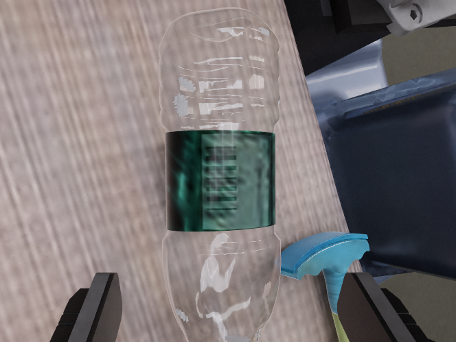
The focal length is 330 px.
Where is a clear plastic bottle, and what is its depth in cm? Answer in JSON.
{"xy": [227, 49], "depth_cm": 14.7}
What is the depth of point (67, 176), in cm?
18.7
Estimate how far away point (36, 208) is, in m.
0.180
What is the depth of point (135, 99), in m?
0.202
